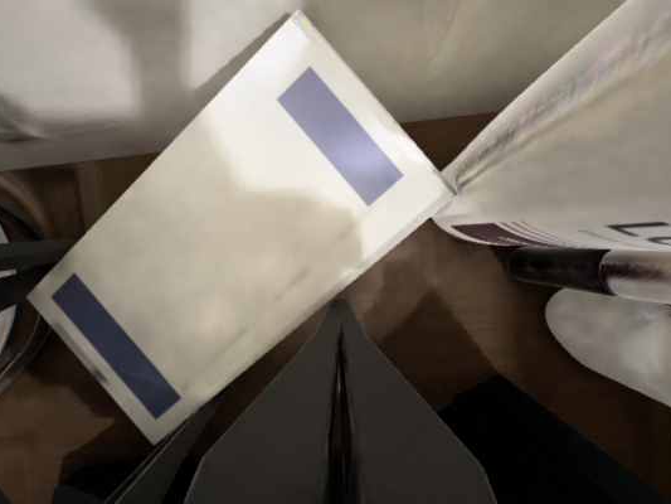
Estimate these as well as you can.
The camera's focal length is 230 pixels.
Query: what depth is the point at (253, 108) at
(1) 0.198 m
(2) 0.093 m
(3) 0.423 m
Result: (2)
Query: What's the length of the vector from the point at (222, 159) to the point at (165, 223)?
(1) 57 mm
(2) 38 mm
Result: (2)
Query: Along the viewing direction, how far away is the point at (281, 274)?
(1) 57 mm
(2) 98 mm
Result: (2)
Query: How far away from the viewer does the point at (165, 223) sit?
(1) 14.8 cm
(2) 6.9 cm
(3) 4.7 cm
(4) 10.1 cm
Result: (4)
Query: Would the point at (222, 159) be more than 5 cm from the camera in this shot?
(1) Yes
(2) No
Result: (1)
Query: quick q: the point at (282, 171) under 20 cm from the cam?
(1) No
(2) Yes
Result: (2)
